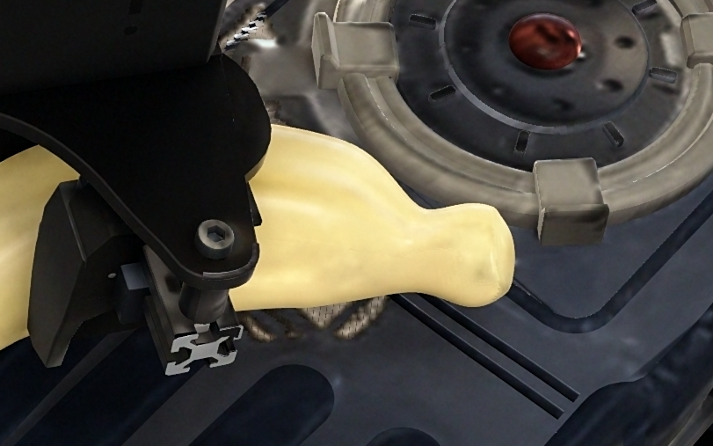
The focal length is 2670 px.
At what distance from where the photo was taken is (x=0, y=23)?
14.25 inches

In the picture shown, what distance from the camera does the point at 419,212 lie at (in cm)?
43.9

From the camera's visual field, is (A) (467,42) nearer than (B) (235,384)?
No

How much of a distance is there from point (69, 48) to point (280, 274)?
0.242 ft

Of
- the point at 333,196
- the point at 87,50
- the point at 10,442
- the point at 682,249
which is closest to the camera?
the point at 87,50

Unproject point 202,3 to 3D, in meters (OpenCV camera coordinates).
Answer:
(-0.021, -0.031, 0.373)

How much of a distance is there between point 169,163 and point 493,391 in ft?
0.396

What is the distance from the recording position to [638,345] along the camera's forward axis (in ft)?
1.594

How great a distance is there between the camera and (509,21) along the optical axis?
1.706 ft

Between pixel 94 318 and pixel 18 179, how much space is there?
26 millimetres

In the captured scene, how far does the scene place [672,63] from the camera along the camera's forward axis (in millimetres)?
520

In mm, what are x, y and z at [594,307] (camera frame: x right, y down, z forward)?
(44, 15, 488)

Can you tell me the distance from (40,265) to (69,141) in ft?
0.128

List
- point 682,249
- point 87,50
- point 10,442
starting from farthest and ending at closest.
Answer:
point 682,249 → point 10,442 → point 87,50

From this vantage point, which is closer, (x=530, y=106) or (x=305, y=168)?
(x=305, y=168)

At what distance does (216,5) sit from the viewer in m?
0.375

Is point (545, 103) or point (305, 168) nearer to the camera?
point (305, 168)

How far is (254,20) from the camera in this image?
523 mm

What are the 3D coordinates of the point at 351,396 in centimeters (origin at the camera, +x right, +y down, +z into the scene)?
(-0.1, 3.1, 47.5)

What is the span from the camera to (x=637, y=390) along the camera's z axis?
48.1 cm

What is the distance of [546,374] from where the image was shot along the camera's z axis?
0.480m

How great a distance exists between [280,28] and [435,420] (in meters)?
0.091

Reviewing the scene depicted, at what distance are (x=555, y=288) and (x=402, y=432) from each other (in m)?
0.042
